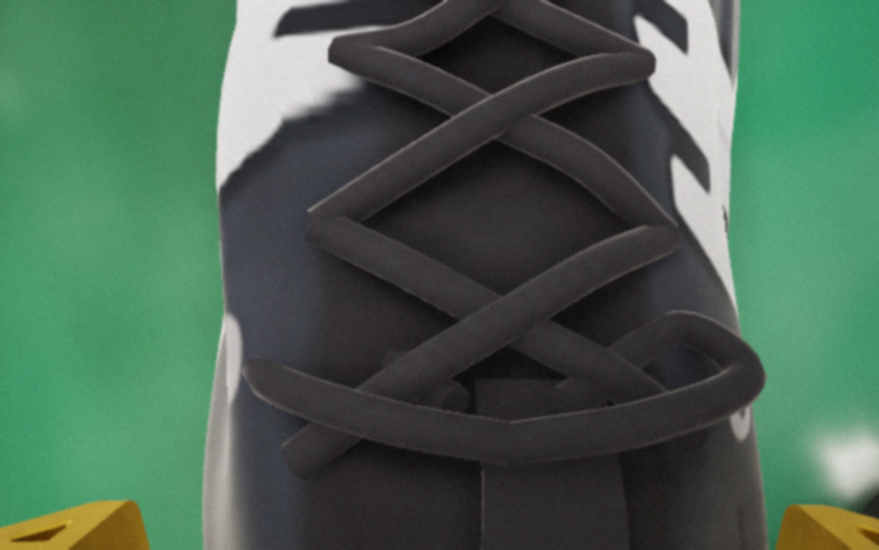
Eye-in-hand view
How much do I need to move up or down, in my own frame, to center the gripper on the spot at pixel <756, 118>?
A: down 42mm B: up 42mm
B: up 42mm
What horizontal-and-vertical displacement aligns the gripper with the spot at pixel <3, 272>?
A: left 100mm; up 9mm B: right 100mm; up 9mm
A: left 100mm; up 9mm
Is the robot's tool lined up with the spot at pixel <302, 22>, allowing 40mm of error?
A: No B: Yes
A: No
